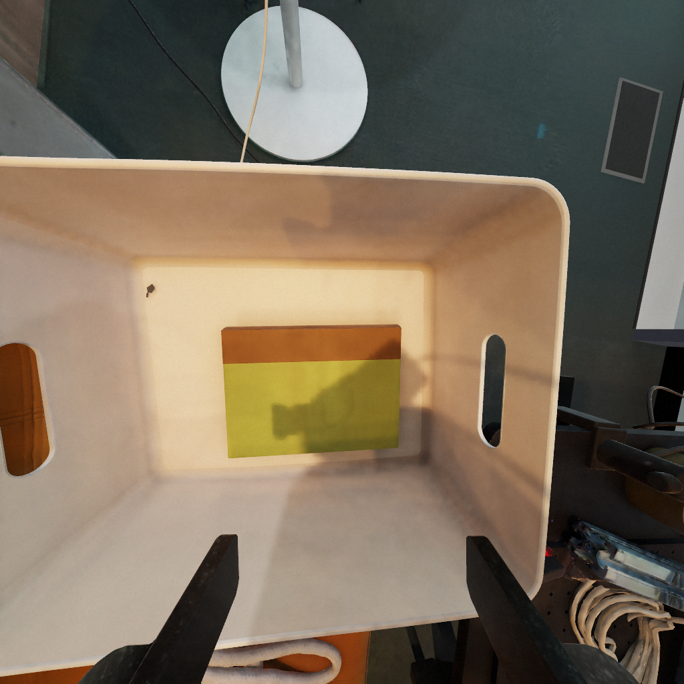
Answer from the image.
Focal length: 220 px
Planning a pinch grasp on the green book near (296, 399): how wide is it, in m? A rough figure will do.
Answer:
I'd estimate 0.20 metres.
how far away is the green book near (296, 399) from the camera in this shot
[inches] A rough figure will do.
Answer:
Looks like 10 inches.
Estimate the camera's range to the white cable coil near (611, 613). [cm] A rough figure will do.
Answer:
Close to 27 centimetres.
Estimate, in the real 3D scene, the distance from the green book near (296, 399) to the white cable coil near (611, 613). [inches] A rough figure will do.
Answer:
roughly 18 inches
